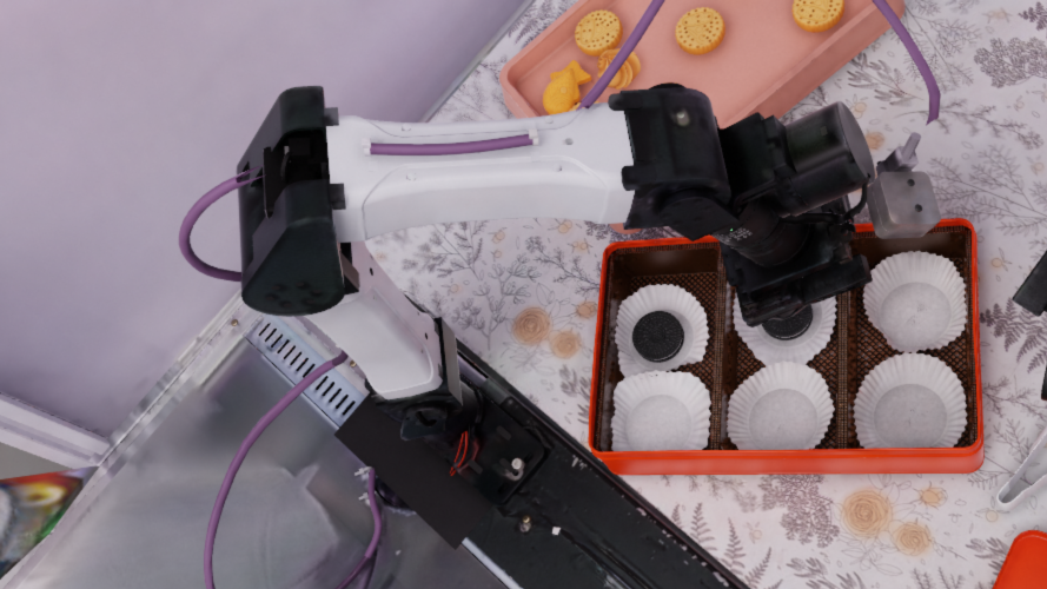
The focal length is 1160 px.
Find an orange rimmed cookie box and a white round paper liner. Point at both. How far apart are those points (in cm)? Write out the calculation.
Orange rimmed cookie box: pixel (701, 461), depth ≈ 97.1 cm
White round paper liner: pixel (901, 410), depth ≈ 97.1 cm
Gap across the image ≈ 17.3 cm
Depth gap = 97.1 - 97.1 = 0.0 cm
Distance = sqrt(gap across the image^2 + depth gap^2) = sqrt(17.3^2 + 0.0^2) = 17.3 cm
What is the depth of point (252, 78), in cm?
109.8
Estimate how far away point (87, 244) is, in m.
1.072
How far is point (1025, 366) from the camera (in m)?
0.957
